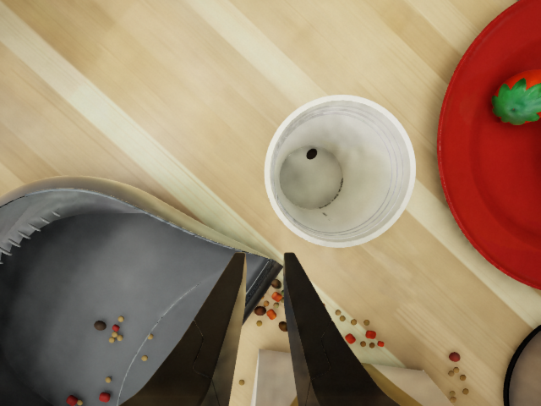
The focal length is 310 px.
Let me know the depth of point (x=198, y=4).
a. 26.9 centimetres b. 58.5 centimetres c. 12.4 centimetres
a
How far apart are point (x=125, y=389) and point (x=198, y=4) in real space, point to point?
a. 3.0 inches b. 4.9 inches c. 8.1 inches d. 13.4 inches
d
